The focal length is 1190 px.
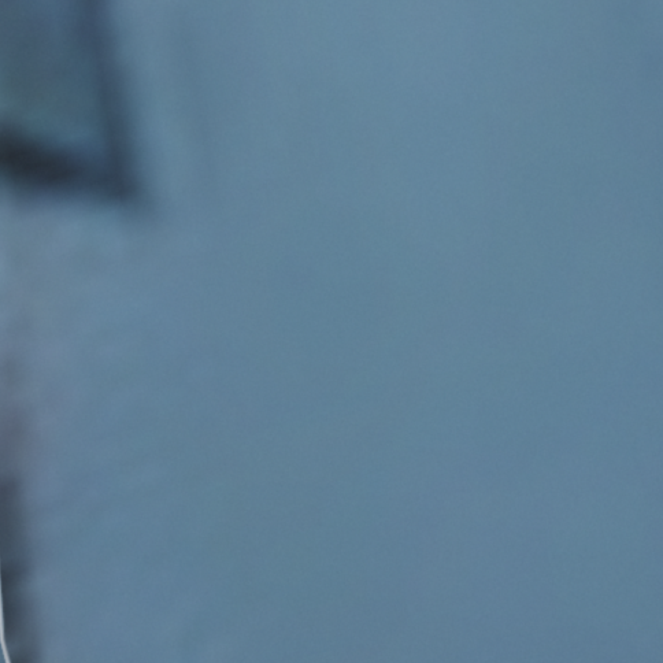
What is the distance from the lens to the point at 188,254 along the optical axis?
0.08 metres

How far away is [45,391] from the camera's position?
0.08 m

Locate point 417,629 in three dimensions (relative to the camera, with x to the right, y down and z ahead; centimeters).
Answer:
(0.5, 1.8, 7.3)

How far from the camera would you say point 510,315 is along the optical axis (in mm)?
75

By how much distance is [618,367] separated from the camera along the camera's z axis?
7.3 cm

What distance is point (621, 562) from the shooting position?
7.1 cm

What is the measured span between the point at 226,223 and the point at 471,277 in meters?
0.02

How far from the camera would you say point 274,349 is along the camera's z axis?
0.08m

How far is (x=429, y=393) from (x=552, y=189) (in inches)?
0.59

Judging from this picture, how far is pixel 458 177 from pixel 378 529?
0.90 inches

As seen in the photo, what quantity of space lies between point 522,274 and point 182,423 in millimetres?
24

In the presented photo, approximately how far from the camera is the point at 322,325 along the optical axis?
3.04 inches

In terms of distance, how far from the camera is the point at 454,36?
0.253 ft

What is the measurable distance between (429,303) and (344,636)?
0.02m

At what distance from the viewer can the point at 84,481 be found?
7.9cm

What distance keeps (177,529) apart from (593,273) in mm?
31

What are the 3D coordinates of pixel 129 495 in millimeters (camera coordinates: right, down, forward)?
(-13, 11, 79)

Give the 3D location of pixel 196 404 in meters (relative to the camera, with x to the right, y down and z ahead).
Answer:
(-0.009, 0.005, 0.078)
